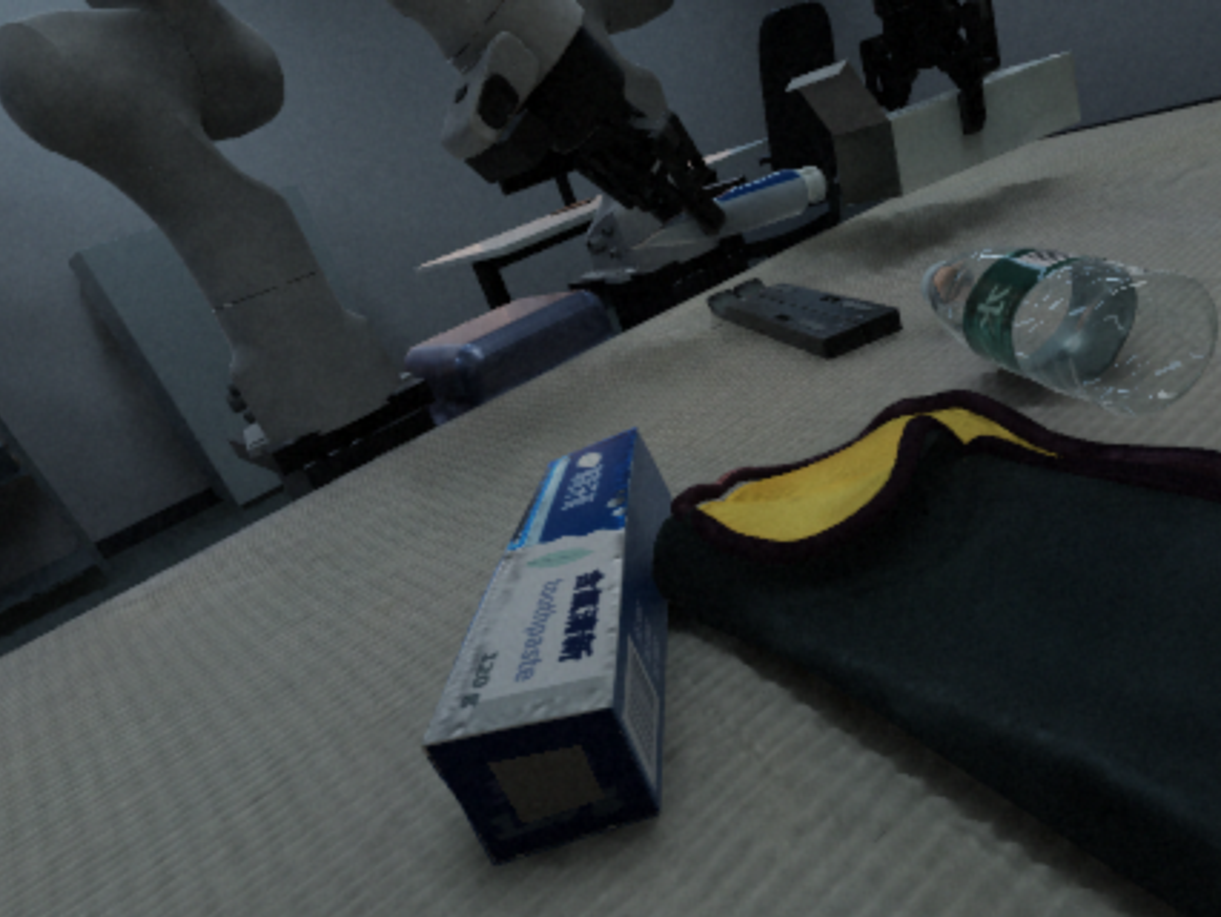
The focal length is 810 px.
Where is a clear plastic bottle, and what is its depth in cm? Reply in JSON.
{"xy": [1099, 339], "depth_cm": 33.1}
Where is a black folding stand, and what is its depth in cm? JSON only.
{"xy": [798, 328], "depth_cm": 59.9}
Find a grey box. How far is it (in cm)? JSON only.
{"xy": [901, 144], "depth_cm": 70.8}
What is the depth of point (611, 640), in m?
0.247
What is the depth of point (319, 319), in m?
0.791
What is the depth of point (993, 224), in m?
0.773
